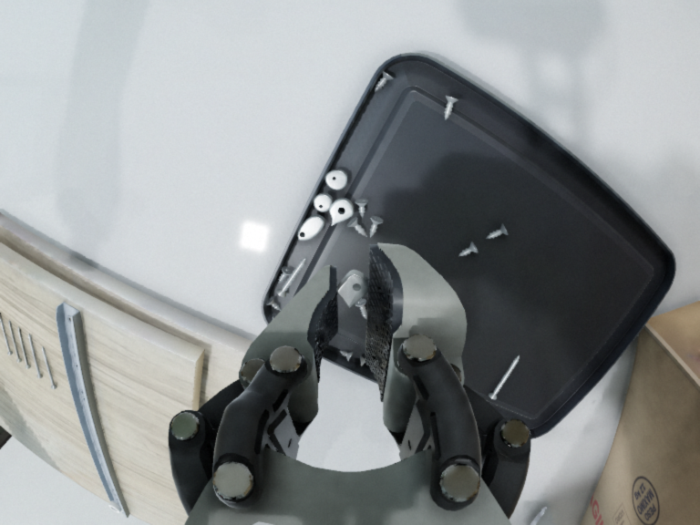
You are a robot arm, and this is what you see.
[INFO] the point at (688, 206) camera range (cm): 15
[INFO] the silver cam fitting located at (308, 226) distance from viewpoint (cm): 17
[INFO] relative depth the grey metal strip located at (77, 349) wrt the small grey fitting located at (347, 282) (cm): 6
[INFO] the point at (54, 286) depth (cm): 19
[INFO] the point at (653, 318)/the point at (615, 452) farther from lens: point at (615, 452)
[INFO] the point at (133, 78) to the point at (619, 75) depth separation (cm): 3
